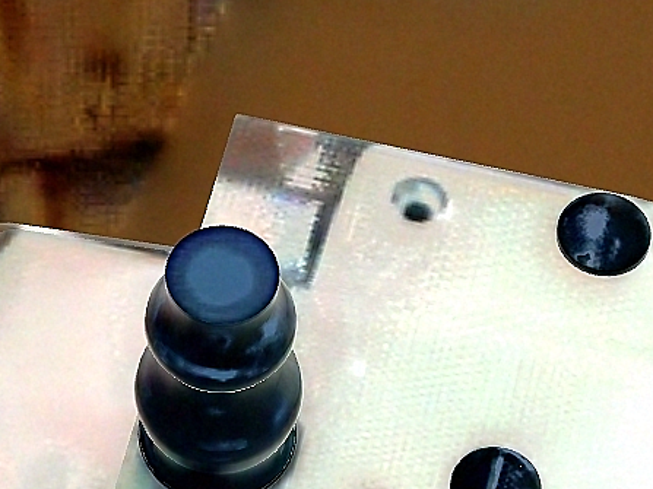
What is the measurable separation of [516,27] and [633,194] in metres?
0.046

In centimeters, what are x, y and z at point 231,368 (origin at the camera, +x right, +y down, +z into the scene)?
(-1.1, 1.4, 34.4)

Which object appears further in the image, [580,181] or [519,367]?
[580,181]

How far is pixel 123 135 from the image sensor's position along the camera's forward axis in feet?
2.100

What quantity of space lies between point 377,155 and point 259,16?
9.94 inches

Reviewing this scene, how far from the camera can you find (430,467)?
37.4cm

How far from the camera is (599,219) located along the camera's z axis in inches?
15.69

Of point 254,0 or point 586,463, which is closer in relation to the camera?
point 586,463

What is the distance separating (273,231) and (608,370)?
48mm

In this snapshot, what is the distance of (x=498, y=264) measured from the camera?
1.303 feet

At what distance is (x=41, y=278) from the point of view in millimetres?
392

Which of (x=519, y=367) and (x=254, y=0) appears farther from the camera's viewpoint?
(x=254, y=0)

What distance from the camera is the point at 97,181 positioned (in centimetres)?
63.5

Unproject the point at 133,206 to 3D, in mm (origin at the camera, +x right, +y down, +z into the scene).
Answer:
(-40, -8, 634)

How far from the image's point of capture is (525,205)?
403 mm

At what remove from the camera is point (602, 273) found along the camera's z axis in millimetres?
396

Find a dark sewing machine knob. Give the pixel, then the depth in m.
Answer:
(233,362), 0.343 m
